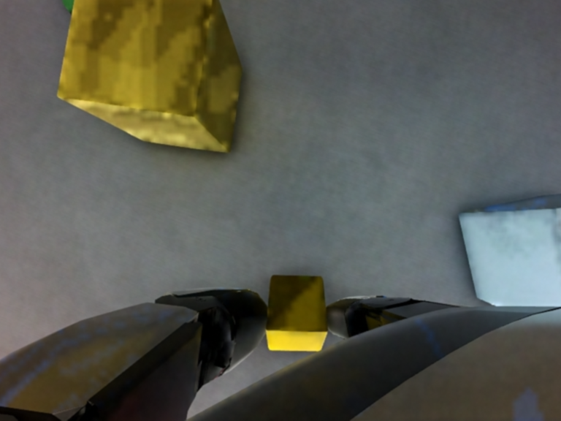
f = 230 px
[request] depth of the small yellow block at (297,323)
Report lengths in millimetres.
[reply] 106
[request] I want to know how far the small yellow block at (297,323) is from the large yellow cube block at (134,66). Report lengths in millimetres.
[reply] 135
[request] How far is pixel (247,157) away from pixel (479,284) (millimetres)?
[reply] 175
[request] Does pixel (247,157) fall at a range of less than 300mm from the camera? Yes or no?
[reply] Yes.
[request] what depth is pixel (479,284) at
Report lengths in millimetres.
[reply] 143
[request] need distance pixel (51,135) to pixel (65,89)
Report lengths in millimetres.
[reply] 90
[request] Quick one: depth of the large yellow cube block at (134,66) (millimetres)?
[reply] 104
